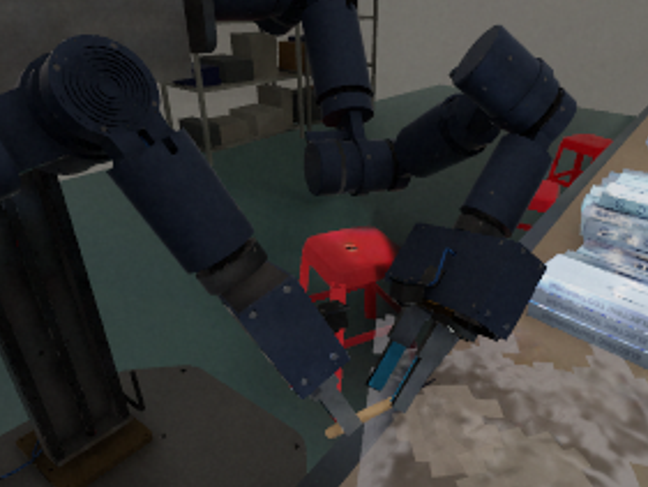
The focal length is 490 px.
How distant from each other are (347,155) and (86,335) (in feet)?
1.960

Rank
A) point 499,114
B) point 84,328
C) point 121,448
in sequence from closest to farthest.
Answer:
point 499,114, point 84,328, point 121,448

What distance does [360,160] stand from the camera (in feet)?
2.176

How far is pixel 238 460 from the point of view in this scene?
966 millimetres

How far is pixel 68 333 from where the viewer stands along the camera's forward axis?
91.6cm

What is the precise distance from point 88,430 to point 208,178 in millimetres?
807

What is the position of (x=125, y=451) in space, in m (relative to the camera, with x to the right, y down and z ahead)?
(-0.365, 0.398, 0.987)

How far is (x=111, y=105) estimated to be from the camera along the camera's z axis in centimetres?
33.2

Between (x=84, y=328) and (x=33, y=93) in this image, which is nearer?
(x=33, y=93)

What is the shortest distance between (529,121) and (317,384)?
310mm

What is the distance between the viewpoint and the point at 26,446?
3.326 ft

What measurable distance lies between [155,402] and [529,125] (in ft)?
3.218

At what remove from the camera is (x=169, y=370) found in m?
1.209

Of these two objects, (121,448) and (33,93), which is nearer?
(33,93)

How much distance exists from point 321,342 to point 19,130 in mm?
225

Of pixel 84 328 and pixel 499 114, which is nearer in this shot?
pixel 499 114

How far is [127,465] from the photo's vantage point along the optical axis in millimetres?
976

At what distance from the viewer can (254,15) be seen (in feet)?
2.363

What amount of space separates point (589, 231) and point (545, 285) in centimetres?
29.5

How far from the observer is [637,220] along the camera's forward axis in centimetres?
95.7

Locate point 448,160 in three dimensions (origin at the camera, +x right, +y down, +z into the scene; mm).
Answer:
(150, -97, 564)

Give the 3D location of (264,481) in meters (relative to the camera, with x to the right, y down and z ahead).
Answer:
(-0.103, 0.444, 0.920)

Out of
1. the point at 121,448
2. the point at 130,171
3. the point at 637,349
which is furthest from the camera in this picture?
the point at 121,448
